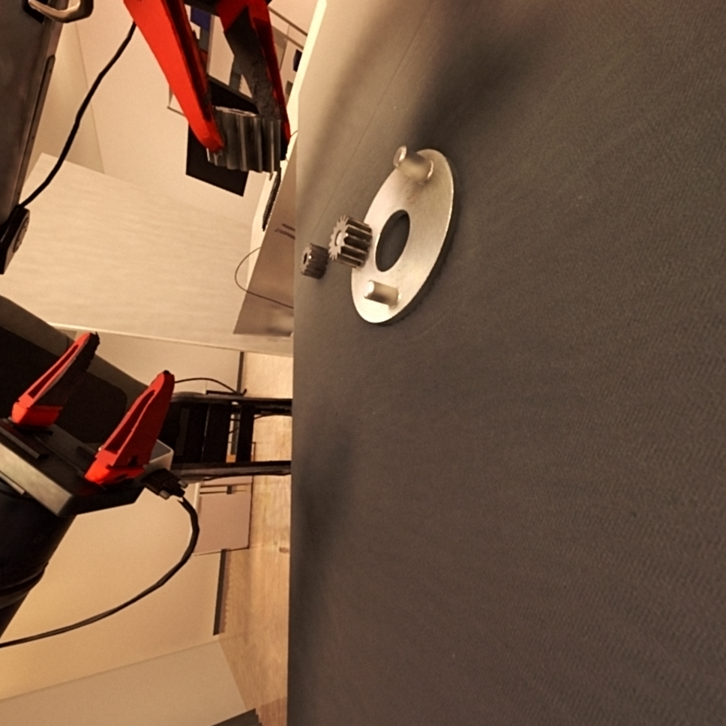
what is distance of point <709, 52> to the camera
a) 6 centimeters b) 3 centimeters c) 10 centimeters
Answer: c)
camera to the planetary gear near <250, 142> distance pls
a) 12 centimeters b) 17 centimeters
Answer: b)
Which object has the greater depth, the silver carrier plate near <427, 190> or point <577, 534>?
a) the silver carrier plate near <427, 190> b) point <577, 534>
Answer: a)
Range to point <473, 46>?
a) 11 centimeters b) 21 centimeters
Answer: b)
depth check: point <723, 13> beyond point <340, 454>?
a) No b) Yes
Answer: a)
Relative to the camera, is point <662, 321> nearer than point <543, 76>?
a) No b) Yes
Answer: b)
